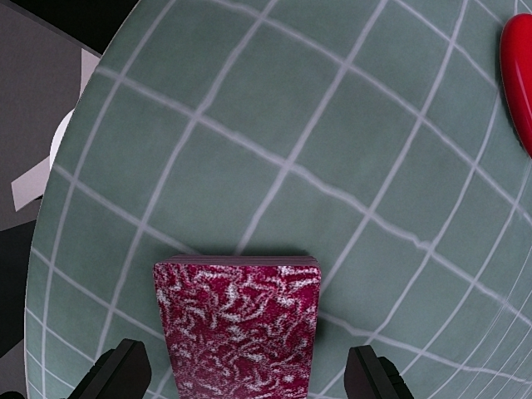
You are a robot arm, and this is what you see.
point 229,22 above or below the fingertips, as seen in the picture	above
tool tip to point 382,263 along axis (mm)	21
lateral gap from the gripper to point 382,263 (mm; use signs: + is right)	58
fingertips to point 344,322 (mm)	48
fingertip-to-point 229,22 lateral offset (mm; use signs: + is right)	-6
